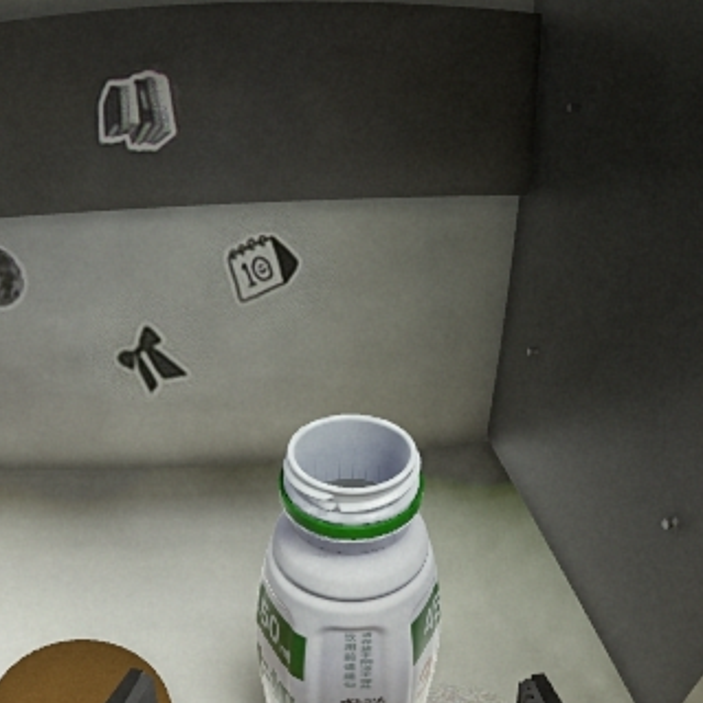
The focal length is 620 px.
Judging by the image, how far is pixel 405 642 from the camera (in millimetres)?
165

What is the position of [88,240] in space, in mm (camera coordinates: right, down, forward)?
(-158, -63, 347)

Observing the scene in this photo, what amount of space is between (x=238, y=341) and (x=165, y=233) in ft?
0.28

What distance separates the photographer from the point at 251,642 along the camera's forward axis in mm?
308

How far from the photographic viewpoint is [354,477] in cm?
18.3

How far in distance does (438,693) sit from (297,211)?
0.28 m

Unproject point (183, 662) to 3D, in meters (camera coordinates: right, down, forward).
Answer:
(-0.086, 0.165, 0.293)

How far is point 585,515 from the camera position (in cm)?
32.2

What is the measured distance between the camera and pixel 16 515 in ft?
1.23

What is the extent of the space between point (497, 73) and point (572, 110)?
2.33 inches

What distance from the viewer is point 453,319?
418 millimetres

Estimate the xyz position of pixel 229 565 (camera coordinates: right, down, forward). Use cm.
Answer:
(-7.2, 13.0, 35.6)

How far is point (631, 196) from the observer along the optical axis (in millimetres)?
257

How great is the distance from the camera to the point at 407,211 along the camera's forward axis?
37.3cm

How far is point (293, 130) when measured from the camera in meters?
0.32

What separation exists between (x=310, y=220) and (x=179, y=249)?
0.267 feet
